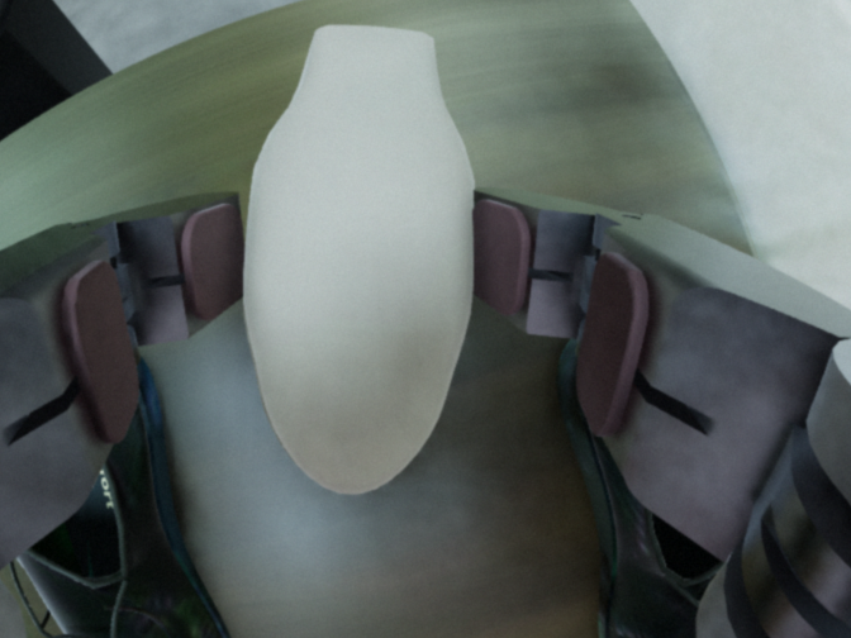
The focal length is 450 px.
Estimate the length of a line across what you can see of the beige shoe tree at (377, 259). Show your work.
Real size ≈ 6.6 cm
Endpoints: (244, 258), (473, 260)
Size in pixels = √((473 − 244)² + (260 − 258)²) = 229 px
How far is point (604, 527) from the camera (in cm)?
20.2
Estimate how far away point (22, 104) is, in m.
0.319
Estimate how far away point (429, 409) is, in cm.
12.3
